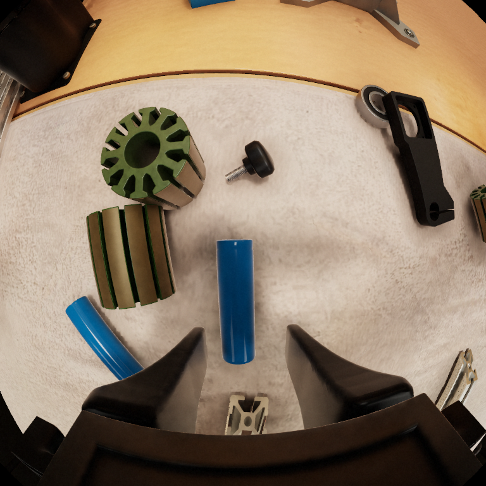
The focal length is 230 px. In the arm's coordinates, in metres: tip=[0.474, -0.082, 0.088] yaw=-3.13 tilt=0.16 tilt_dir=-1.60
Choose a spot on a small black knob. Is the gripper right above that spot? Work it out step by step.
Small black knob: pixel (254, 166)
Where the gripper would land: (245, 333)
Offset right in the image ≈ 0.005 m
Offset up in the image ≈ 0.088 m
Image right, in the arm's axes = (cos(yaw), sin(yaw)) = (cos(-3.13), sin(-3.13)) = (-1.000, -0.012)
Image up, in the arm's axes = (-sin(yaw), cos(yaw)) = (0.012, -1.000)
Move = offset right · image right + offset up · image up = 0.005 · (-1.000, -0.012) + 0.088 · (0.012, -1.000) = (-0.004, -0.088) m
Goal = tip + move = (0.474, -0.082) + (-0.004, -0.088) = (0.470, -0.170) m
Distance to move = √((-0.004)² + (-0.088)²) = 0.088 m
Lined up (within 0.02 m)? 0.088 ≥ 0.02, so no
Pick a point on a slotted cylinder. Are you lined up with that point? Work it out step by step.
Slotted cylinder: pixel (143, 161)
Where the gripper would land: (245, 333)
Offset right in the image ≈ -0.048 m
Offset up in the image ≈ 0.093 m
Image right, in the arm's axes = (cos(yaw), sin(yaw)) = (cos(-3.13), sin(-3.13)) = (-1.000, -0.012)
Image up, in the arm's axes = (-sin(yaw), cos(yaw)) = (0.012, -1.000)
Move = offset right · image right + offset up · image up = -0.048 · (-1.000, -0.012) + 0.093 · (0.012, -1.000) = (0.049, -0.092) m
Goal = tip + move = (0.474, -0.082) + (0.049, -0.092) = (0.523, -0.174) m
Distance to move = √(0.049² + (-0.092)²) = 0.104 m
Lined up (within 0.02 m)? 0.104 ≥ 0.02, so no
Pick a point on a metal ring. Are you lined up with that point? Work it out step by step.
Metal ring: pixel (373, 116)
Where the gripper would land: (245, 333)
Offset right in the image ≈ 0.085 m
Offset up in the image ≈ 0.130 m
Image right, in the arm's axes = (cos(yaw), sin(yaw)) = (cos(-3.13), sin(-3.13)) = (-1.000, -0.012)
Image up, in the arm's axes = (-sin(yaw), cos(yaw)) = (0.012, -1.000)
Move = offset right · image right + offset up · image up = 0.085 · (-1.000, -0.012) + 0.130 · (0.012, -1.000) = (-0.083, -0.131) m
Goal = tip + move = (0.474, -0.082) + (-0.083, -0.131) = (0.391, -0.213) m
Distance to move = √((-0.083)² + (-0.131)²) = 0.155 m
Lined up (within 0.02 m)? 0.155 ≥ 0.02, so no
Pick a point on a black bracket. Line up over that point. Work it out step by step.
Black bracket: pixel (421, 177)
Where the gripper would land: (245, 333)
Offset right in the image ≈ 0.113 m
Offset up in the image ≈ 0.090 m
Image right, in the arm's axes = (cos(yaw), sin(yaw)) = (cos(-3.13), sin(-3.13)) = (-1.000, -0.012)
Image up, in the arm's axes = (-sin(yaw), cos(yaw)) = (0.012, -1.000)
Move = offset right · image right + offset up · image up = 0.113 · (-1.000, -0.012) + 0.090 · (0.012, -1.000) = (-0.112, -0.091) m
Goal = tip + move = (0.474, -0.082) + (-0.112, -0.091) = (0.362, -0.173) m
Distance to move = √((-0.112)² + (-0.091)²) = 0.144 m
Lined up before the move (within 0.02 m)? 0.144 ≥ 0.02, so no
